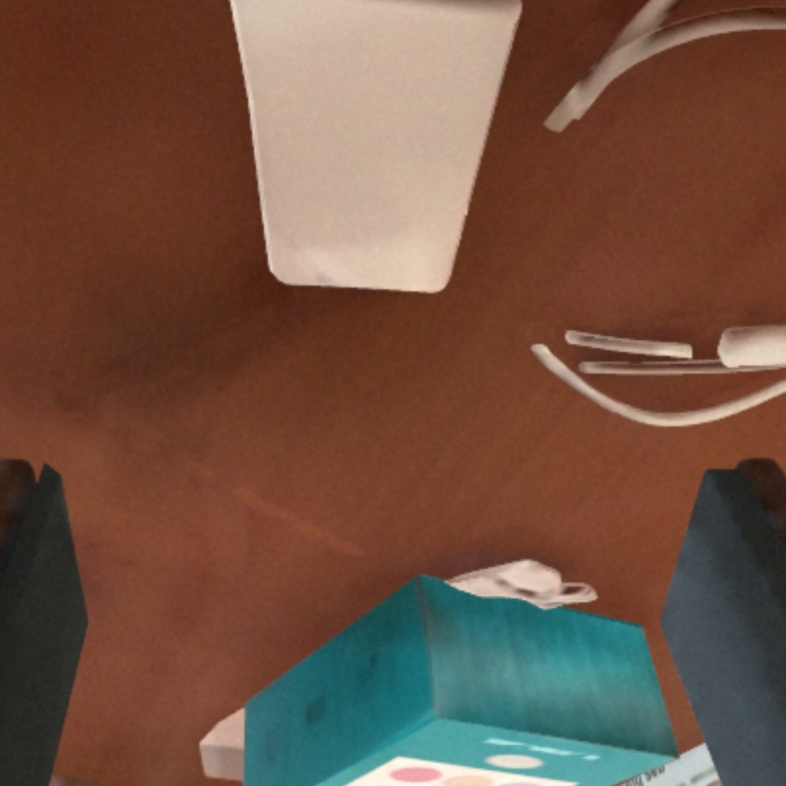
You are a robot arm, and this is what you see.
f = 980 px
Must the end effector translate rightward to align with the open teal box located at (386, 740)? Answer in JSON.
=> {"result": true}
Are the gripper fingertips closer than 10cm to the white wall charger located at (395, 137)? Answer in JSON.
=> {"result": true}
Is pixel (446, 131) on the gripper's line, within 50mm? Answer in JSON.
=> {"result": true}
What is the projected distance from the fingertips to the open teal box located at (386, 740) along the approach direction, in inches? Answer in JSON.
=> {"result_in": 4.4}
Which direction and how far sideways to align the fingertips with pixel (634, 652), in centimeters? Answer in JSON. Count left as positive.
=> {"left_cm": -10.3}
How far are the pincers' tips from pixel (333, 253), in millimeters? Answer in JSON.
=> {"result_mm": 71}
